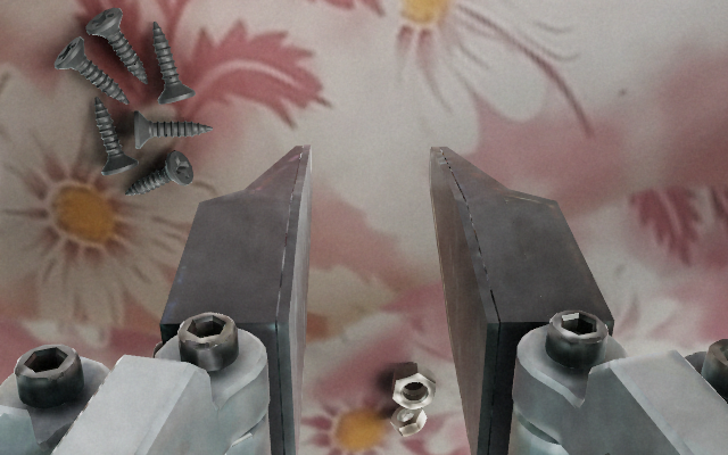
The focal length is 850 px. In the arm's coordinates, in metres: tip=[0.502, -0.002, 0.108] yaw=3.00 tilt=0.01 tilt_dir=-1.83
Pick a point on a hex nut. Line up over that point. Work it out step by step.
Hex nut: pixel (414, 373)
Going straight down, the gripper lands at: (364, 74)
Error right in the image: about 0.013 m
Error up in the image: about -0.075 m
Image right, in the arm's axes = (cos(yaw), sin(yaw)) = (cos(3.00), sin(3.00)) = (-0.990, 0.141)
Image up, in the arm's axes = (-sin(yaw), cos(yaw)) = (-0.141, -0.990)
Move = error right * image right + error up * image up = 0.013 * (-0.990, 0.141) + (-0.075) * (-0.141, -0.990) = (-0.002, 0.076) m
Target = tip + move = (0.502, -0.002) + (-0.002, 0.076) = (0.500, 0.074) m
Length of the move = sqrt((-0.002)^2 + 0.076^2) = 0.076 m
Lined up already (within 0.02 m)? 0.076 >= 0.02, so no
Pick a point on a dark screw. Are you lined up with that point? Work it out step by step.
Dark screw: pixel (107, 84)
Going straight down, the gripper lands at: (364, 74)
Error right in the image: about -0.052 m
Error up in the image: about 0.000 m
Image right, in the arm's axes = (cos(yaw), sin(yaw)) = (cos(3.00), sin(3.00)) = (-0.990, 0.141)
Image up, in the arm's axes = (-sin(yaw), cos(yaw)) = (-0.141, -0.990)
Move = error right * image right + error up * image up = -0.052 * (-0.990, 0.141) + 0.000 * (-0.141, -0.990) = (0.051, -0.007) m
Target = tip + move = (0.502, -0.002) + (0.051, -0.007) = (0.553, -0.009) m
Length of the move = sqrt(0.051^2 + (-0.007)^2) = 0.051 m
Lined up (within 0.02 m)? 0.051 >= 0.02, so no
